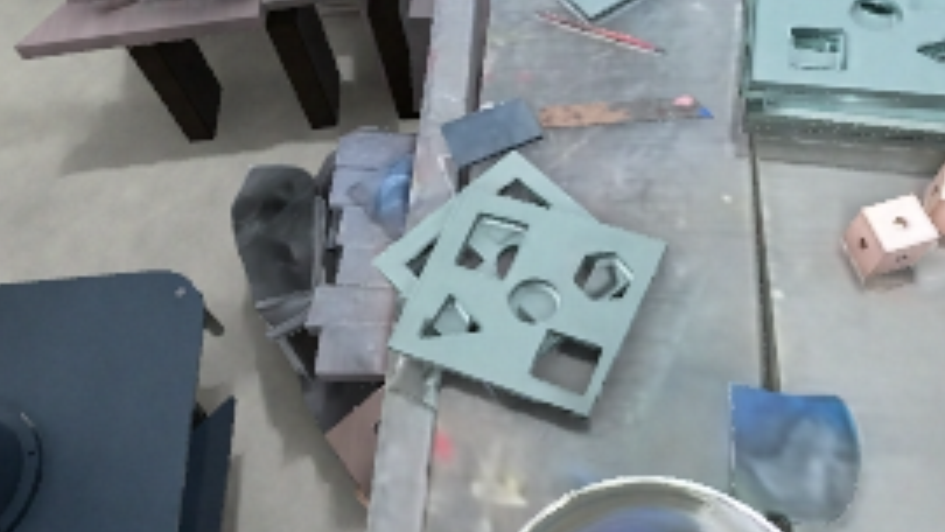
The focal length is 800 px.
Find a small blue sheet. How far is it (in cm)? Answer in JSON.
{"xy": [820, 439], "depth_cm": 41.4}
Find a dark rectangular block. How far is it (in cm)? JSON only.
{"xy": [484, 127], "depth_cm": 53.3}
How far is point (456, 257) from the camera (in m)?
0.480
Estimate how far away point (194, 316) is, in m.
0.990
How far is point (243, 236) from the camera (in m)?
1.076
